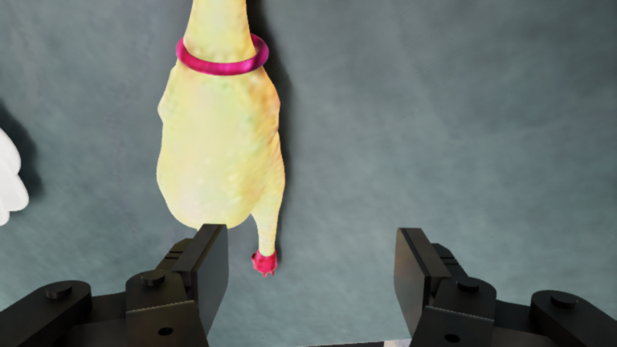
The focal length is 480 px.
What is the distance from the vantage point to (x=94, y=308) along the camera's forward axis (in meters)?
0.105

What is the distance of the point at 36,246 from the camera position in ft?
1.460

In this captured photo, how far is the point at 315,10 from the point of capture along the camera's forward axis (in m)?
0.249

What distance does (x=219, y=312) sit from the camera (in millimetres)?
433

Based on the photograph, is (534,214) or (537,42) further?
(534,214)

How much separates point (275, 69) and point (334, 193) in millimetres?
92

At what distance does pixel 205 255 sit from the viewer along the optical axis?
4.86 inches

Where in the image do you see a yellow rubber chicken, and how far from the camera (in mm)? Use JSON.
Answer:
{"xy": [226, 184], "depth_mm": 259}

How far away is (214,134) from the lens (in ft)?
0.798

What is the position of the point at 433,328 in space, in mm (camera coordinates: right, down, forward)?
(21, 26, 81)

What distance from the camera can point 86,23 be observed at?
28.9cm

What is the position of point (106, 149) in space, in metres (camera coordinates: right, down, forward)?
(-0.148, -0.017, 0.348)

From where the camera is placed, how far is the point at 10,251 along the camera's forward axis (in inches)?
18.12

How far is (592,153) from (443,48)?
101mm

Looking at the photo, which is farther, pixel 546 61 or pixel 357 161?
pixel 357 161

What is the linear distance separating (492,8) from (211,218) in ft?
0.599

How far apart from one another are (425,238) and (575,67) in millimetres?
154

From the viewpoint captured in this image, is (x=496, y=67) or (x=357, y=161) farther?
(x=357, y=161)
